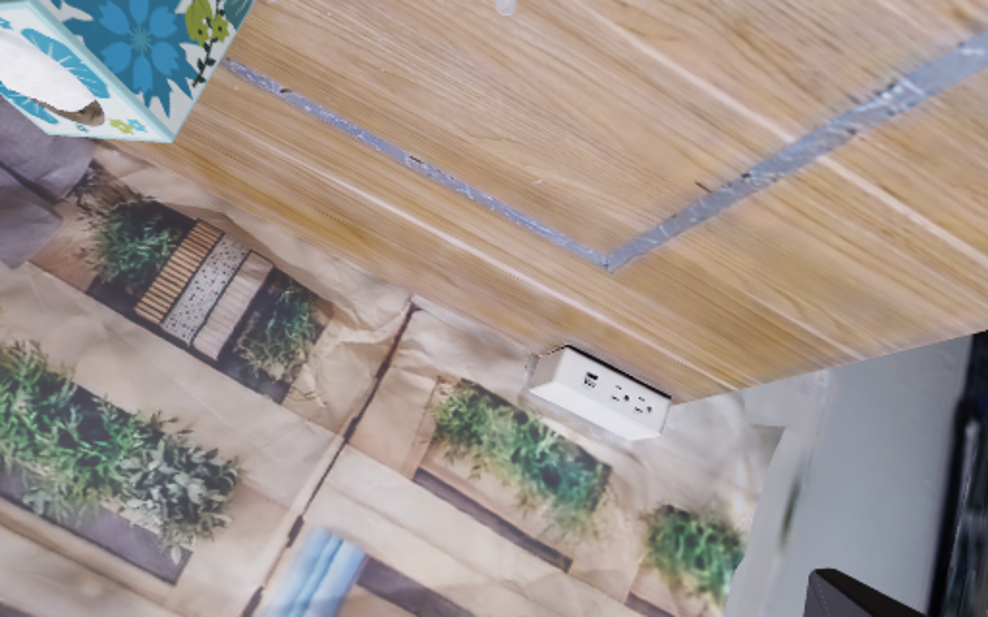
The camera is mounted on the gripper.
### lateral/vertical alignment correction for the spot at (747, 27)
right: 161 mm and up: 44 mm

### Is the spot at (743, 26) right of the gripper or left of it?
right

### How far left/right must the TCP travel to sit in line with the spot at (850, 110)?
right: 225 mm

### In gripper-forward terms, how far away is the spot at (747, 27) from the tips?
about 374 mm

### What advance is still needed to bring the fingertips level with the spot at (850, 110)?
about 380 mm

